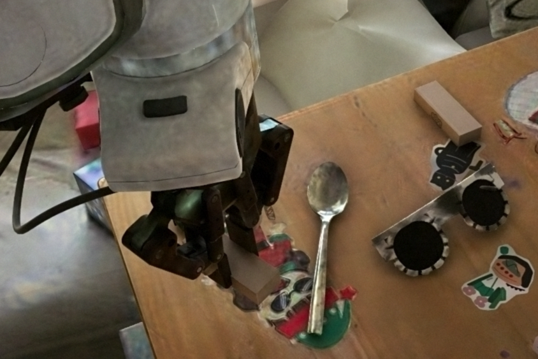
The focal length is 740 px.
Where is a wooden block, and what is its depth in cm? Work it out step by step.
Location: (254, 285)
Endpoints: (232, 286), (254, 254)
Apparent size = √((254 − 232)² + (286 − 254)²) = 39 px
Real size ≈ 2.8 cm
Depth = focal length × real size ÷ apparent size = 740 × 2.8 ÷ 39 = 53.1 cm
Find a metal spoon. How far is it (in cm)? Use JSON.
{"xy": [326, 194], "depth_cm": 64.7}
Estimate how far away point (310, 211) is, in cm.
64.2
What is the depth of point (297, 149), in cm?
69.5
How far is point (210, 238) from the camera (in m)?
0.468
